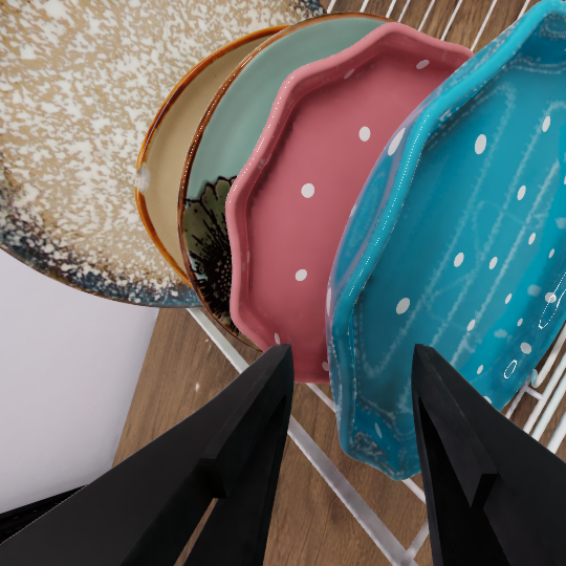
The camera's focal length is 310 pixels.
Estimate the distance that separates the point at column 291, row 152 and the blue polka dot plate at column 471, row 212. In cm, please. approximately 8.0 centimetres
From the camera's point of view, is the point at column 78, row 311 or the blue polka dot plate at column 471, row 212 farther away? the point at column 78, row 311
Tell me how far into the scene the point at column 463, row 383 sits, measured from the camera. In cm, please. approximately 6.4 centimetres
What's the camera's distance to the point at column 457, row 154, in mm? approximately 88 millimetres
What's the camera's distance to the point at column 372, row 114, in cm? approximately 13.8 centimetres
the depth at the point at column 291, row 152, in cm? approximately 13.4 centimetres
